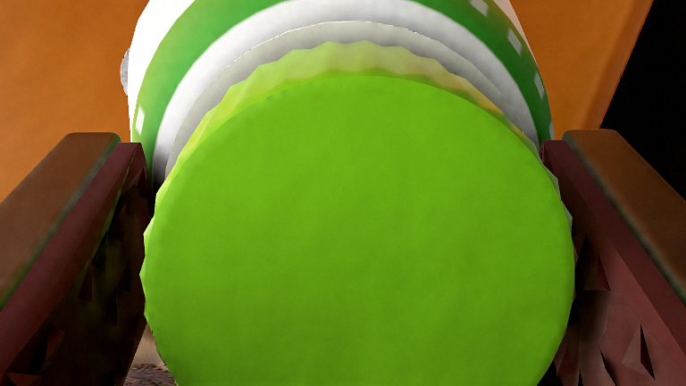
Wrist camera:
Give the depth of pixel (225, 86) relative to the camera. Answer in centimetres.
6.5 cm.
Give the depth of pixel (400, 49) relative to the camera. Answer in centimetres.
6.0 cm.
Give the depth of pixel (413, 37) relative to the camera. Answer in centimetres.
6.4 cm.
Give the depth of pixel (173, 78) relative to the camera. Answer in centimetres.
7.2 cm.
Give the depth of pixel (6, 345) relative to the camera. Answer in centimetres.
4.3 cm.
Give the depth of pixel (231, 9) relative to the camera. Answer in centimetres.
7.2 cm.
